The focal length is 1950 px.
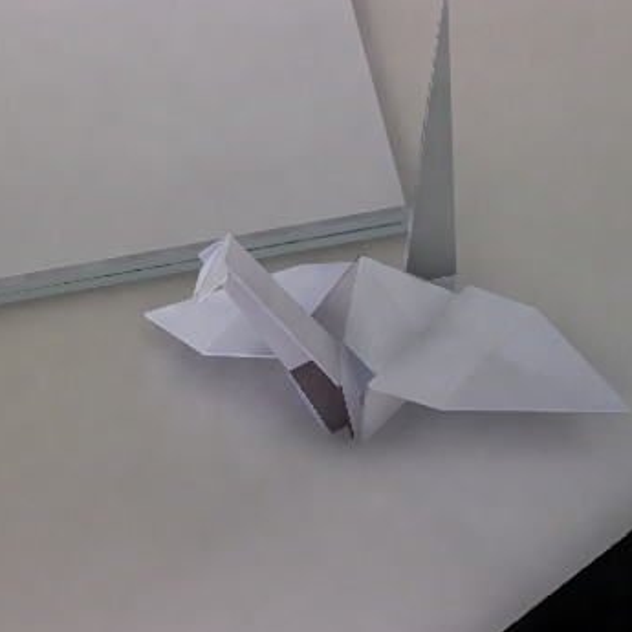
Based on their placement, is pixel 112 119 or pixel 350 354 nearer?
pixel 350 354

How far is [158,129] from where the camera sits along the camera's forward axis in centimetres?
31.3

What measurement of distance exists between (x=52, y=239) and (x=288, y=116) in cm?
4.5

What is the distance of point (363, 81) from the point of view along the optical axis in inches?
12.43

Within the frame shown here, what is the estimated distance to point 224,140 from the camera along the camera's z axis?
30.6cm

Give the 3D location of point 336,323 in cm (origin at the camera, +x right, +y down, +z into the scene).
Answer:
(0.2, 0.1, 23.9)

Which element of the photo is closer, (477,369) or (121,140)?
(477,369)

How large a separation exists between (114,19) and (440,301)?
0.131 m

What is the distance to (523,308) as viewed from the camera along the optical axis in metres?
0.240

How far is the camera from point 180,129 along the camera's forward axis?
31.2 centimetres

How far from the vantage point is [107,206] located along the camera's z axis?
0.966 feet

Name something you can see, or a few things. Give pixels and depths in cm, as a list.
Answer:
- white paper crane (330,323): 23.9 cm

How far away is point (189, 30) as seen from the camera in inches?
13.47

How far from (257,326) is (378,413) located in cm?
2.2

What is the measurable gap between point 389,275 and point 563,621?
56 millimetres

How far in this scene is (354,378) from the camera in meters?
0.249

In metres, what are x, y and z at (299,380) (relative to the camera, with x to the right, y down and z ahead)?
(-0.002, 0.008, 0.239)
